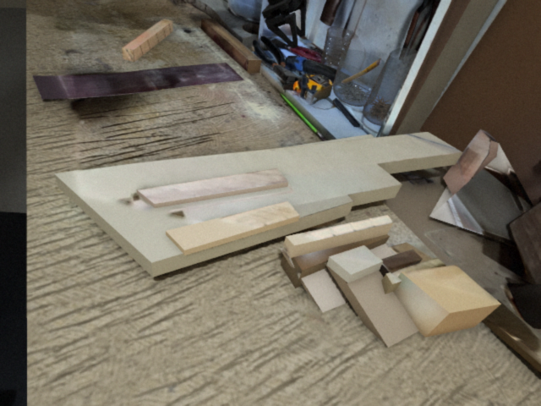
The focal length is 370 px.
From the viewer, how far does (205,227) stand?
0.45 meters

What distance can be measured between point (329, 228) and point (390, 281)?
0.10m

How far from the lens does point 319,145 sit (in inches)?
24.58

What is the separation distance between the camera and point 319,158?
59.7 centimetres

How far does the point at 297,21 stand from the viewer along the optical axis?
41.87 inches

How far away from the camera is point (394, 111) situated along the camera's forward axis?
68.5cm

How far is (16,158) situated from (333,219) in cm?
162.2

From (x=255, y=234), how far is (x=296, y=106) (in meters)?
0.46

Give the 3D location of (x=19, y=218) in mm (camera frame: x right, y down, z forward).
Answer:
(-740, 46, 1098)

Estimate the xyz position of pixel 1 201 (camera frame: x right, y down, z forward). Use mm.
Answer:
(-1043, -5, 1445)

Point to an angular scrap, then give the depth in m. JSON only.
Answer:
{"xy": [476, 183], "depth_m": 0.658}

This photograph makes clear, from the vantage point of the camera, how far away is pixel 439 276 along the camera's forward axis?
45.8 centimetres

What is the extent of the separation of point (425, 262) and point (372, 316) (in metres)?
0.11

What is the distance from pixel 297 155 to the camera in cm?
59.4

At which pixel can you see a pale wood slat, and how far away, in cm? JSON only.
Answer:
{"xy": [237, 228], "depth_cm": 45.2}

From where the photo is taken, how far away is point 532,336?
19.08 inches

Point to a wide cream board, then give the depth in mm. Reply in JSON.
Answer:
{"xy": [346, 177], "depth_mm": 572}

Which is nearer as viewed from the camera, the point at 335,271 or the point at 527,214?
the point at 335,271

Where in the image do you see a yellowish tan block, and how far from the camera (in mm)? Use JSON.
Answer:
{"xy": [427, 299], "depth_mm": 436}

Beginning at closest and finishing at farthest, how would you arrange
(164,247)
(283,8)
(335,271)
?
1. (164,247)
2. (335,271)
3. (283,8)

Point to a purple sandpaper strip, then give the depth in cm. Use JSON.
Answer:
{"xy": [190, 76], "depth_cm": 81.6}

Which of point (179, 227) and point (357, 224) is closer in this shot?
point (179, 227)

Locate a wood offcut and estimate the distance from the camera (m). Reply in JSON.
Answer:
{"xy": [381, 321], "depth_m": 0.448}
